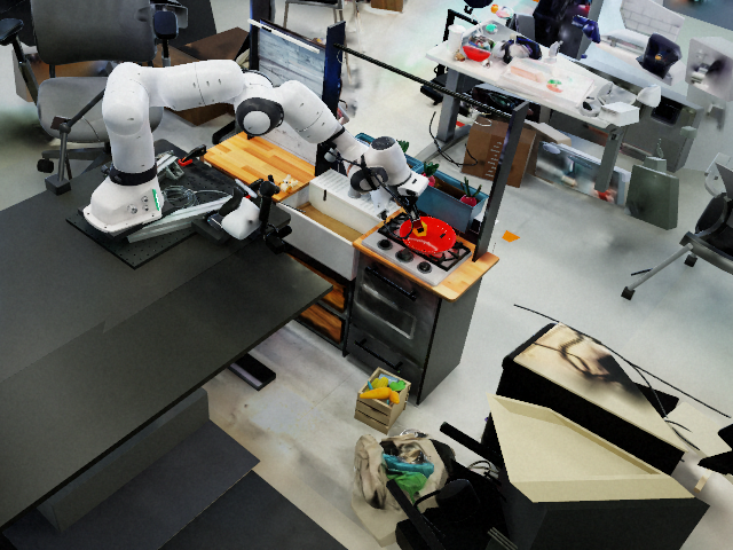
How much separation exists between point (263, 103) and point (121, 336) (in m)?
0.682

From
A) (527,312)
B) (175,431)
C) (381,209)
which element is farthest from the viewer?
(527,312)

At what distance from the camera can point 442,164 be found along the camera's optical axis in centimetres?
390.5

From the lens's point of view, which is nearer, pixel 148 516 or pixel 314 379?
pixel 148 516

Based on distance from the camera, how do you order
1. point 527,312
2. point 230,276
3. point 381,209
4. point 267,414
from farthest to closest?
1. point 527,312
2. point 267,414
3. point 381,209
4. point 230,276

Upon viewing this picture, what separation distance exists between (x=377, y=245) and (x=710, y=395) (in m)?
1.450

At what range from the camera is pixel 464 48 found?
3.454 meters

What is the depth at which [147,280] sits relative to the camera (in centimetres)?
200.9

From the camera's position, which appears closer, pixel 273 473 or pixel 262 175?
pixel 273 473

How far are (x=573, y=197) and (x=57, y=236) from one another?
8.388 feet

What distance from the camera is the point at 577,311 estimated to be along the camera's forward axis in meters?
3.133

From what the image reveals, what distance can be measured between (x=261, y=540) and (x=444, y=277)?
37.81 inches

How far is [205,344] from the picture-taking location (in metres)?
1.860

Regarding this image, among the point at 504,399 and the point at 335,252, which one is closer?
the point at 504,399

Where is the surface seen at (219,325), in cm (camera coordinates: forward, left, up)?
(191.1, 37.5, -13.0)

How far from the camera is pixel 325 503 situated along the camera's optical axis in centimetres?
233.9

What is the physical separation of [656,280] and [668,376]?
0.591 meters

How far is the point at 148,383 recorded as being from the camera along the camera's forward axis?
5.747 ft

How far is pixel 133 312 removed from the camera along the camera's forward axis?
191.6 centimetres

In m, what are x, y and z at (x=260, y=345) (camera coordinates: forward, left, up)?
(2.819, 0.398, -0.265)

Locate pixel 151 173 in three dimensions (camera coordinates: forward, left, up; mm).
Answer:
(2047, 587, 277)

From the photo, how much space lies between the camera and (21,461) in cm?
156.6

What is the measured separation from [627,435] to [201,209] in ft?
4.439
